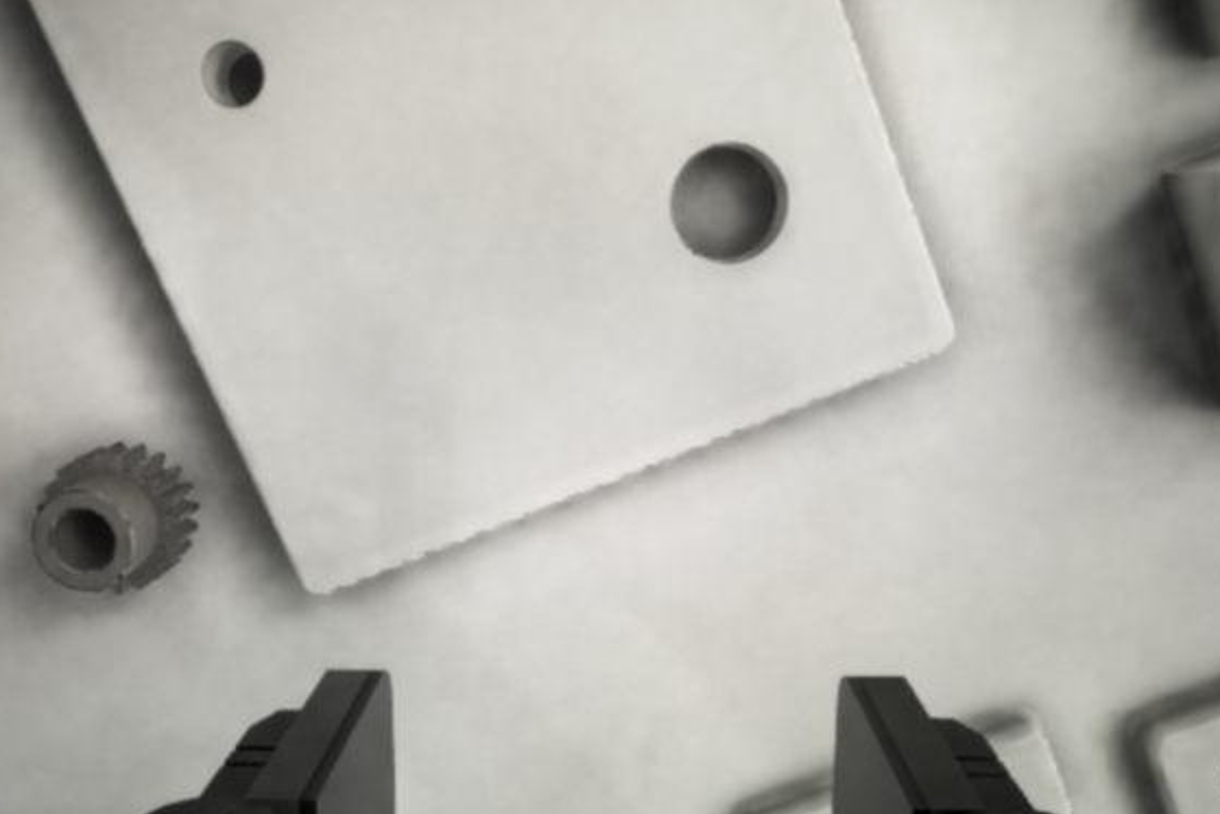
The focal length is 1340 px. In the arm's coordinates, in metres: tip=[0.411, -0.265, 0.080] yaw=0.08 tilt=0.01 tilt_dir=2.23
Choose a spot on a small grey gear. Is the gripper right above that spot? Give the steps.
Small grey gear: pixel (99, 498)
Going straight down, the gripper lands at: (615, 594)
Gap right in the image ≈ -0.076 m
Gap up in the image ≈ 0.020 m
Image right, in the arm's axes = (cos(yaw), sin(yaw)) = (cos(0.08), sin(0.08)) = (0.997, 0.080)
Image up, in the arm's axes = (-sin(yaw), cos(yaw)) = (-0.080, 0.997)
Move = gap right · image right + gap up · image up = -0.076 · (0.997, 0.080) + 0.020 · (-0.080, 0.997) = (-0.077, 0.014) m
Target = tip + move = (0.411, -0.265) + (-0.077, 0.014) = (0.334, -0.251) m
Distance to move = √((-0.077)² + 0.014²) = 0.078 m
Lined up (within 0.02 m)? 0.078 ≥ 0.02, so no
